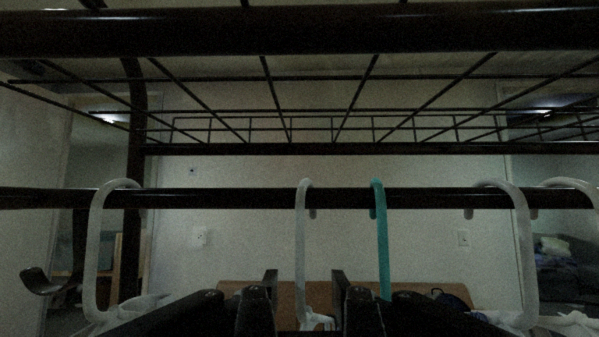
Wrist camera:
(1) What is the depth value of point <55, 28>? In cm, please.
Solution: 8.2
(2) depth from camera for point <278, 177>
In cm, please.
Solution: 192.6
(3) Give the depth of the clothes rack @ <444, 23> relative to the camera. In cm, please.
Solution: 7.8
(4) Compute the depth of point <278, 40> in camera coordinates. In cm, please.
Solution: 8.3
(5) Which is the far one, the teal clothes hanger @ <382, 253> or point <88, 37>?
Solution: teal clothes hanger @ <382, 253>
(6) Need the closer of the white hanger @ <306, 324> and point <119, 0> to the camera.
Solution: white hanger @ <306, 324>
(7) In three-dimensional space, how far apart are the teal clothes hanger @ <382, 253> and point <88, 37>? In cm, please.
Solution: 17.7
(8) What is the distance between the camera and point <175, 336>? In cm, please.
Solution: 8.1
